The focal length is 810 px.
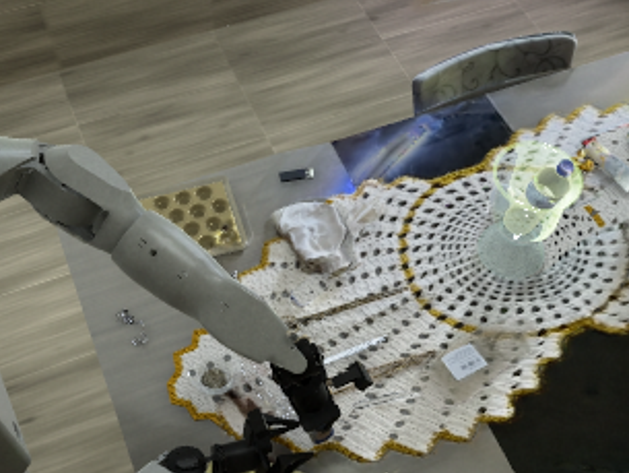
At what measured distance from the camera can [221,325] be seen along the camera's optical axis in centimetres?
119.5

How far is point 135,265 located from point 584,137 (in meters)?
1.191

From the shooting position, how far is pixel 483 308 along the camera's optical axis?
1.651 meters

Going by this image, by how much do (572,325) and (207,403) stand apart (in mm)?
745

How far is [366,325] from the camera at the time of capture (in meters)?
1.624

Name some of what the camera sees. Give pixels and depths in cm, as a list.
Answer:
- white crocheted cloth [384,416]: 151.1 cm
- clear plastic bag [477,354]: 158.5 cm
- glass vase [514,168]: 160.3 cm

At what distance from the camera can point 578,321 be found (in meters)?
1.637

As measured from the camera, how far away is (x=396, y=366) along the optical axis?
61.87 inches

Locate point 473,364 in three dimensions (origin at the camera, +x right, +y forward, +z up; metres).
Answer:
(0.310, 1.572, -0.250)

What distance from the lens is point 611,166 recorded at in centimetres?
183.9

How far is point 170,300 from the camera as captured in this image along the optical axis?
1210mm

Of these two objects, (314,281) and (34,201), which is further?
(314,281)

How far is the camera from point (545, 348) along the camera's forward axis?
160.0cm

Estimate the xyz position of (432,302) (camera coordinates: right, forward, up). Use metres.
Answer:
(0.241, 1.657, -0.135)

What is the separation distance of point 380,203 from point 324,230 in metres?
0.157

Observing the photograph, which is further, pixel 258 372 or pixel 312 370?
pixel 258 372

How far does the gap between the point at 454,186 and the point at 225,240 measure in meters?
0.526

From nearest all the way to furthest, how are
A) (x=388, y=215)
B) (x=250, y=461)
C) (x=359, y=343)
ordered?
(x=250, y=461) < (x=359, y=343) < (x=388, y=215)
